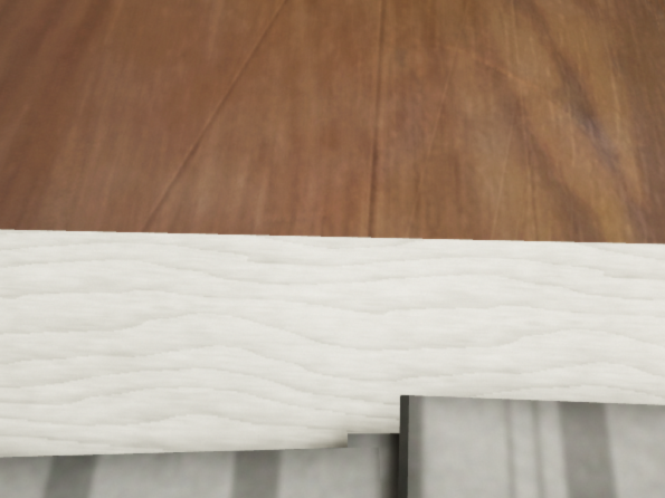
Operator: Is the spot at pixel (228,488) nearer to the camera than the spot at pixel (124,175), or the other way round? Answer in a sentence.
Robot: Looking at the spot at pixel (124,175) and the spot at pixel (228,488), the camera sits closer to the spot at pixel (228,488).
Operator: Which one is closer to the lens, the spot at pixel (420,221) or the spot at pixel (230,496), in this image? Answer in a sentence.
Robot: Measured from the camera, the closer of the spot at pixel (420,221) and the spot at pixel (230,496) is the spot at pixel (230,496).
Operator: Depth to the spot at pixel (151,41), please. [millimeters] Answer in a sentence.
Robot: The spot at pixel (151,41) sits 357 mm from the camera.
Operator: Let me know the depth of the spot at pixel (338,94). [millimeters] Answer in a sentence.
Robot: The spot at pixel (338,94) appears at a camera distance of 337 mm.
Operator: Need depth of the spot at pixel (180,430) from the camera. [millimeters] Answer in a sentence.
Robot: From where the picture was taken, the spot at pixel (180,430) is about 154 mm away.
